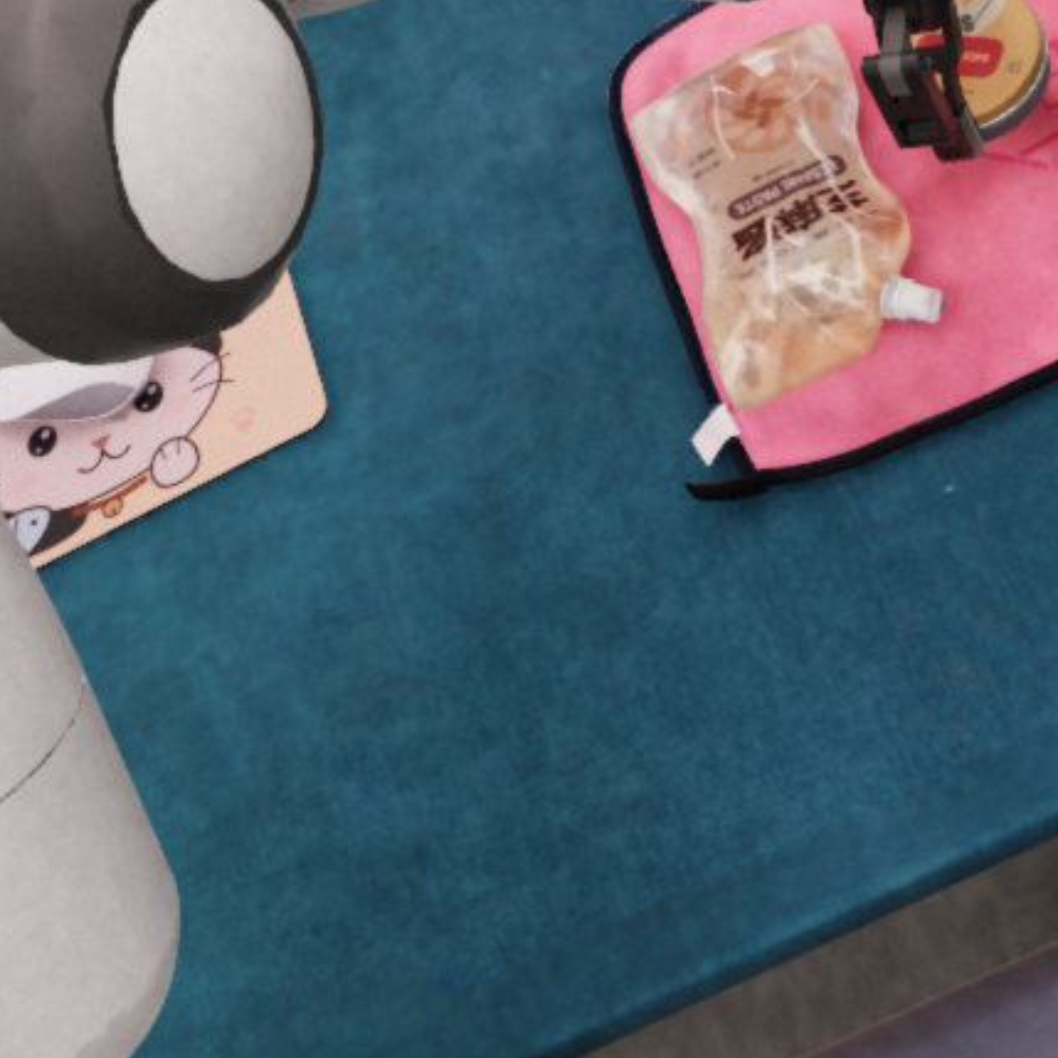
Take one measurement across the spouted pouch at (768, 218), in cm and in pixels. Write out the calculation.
Actual size ≈ 8.7 cm
Endpoints: (700, 245), (875, 178)
Apparent size = √((875 - 700)² + (245 - 178)²) = 187 px
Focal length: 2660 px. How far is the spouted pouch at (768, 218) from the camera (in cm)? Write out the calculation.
Depth = focal length × actual size / apparent size = 2660 × 8.7 / 187 = 123.8 cm
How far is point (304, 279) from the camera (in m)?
1.344
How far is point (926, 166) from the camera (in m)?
1.236
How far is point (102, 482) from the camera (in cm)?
132.3
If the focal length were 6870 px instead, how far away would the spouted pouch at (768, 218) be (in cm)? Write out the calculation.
Depth = focal length × actual size / apparent size = 6870 × 8.7 / 187 = 319.6 cm
